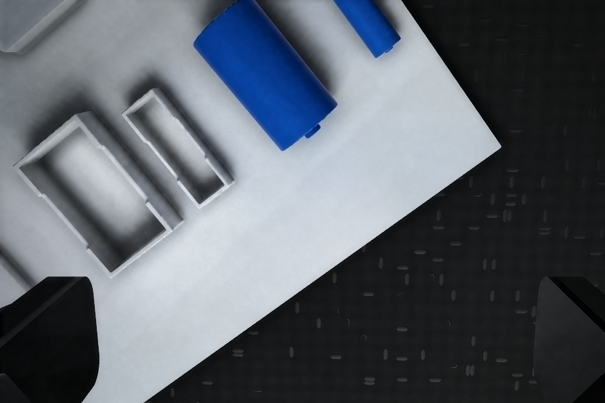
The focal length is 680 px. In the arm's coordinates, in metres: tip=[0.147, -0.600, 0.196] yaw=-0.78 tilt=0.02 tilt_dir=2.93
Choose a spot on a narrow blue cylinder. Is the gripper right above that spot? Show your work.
Narrow blue cylinder: pixel (358, 17)
Spot straight below the gripper: (332, 166)
Offset right in the picture ~ 0.011 m
Offset up in the picture ~ 0.066 m
Picture right, in the arm's axes = (cos(yaw), sin(yaw)) = (cos(-0.78), sin(-0.78)) = (0.711, -0.703)
Picture up, in the arm's axes = (-sin(yaw), cos(yaw)) = (0.703, 0.711)
Move = offset right * picture right + offset up * picture up = 0.011 * (0.711, -0.703) + 0.066 * (0.703, 0.711) = (0.054, 0.039) m
New position = tip + move = (0.147, -0.600) + (0.054, 0.039) = (0.201, -0.561) m
Length of the move = sqrt(0.054**2 + 0.039**2) = 0.067 m
Lined up (within 0.02 m)? 0.067 >= 0.02, so no
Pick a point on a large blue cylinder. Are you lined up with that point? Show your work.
Large blue cylinder: pixel (260, 84)
Spot straight below the gripper: (332, 166)
Offset right in the picture ~ -0.029 m
Offset up in the picture ~ 0.039 m
Picture right, in the arm's axes = (cos(yaw), sin(yaw)) = (cos(-0.78), sin(-0.78)) = (0.711, -0.703)
Picture up, in the arm's axes = (-sin(yaw), cos(yaw)) = (0.703, 0.711)
Move = offset right * picture right + offset up * picture up = -0.029 * (0.711, -0.703) + 0.039 * (0.703, 0.711) = (0.007, 0.048) m
New position = tip + move = (0.147, -0.600) + (0.007, 0.048) = (0.154, -0.552) m
Length of the move = sqrt(0.007**2 + 0.048**2) = 0.049 m
Lined up (within 0.02 m)? 0.049 >= 0.02, so no
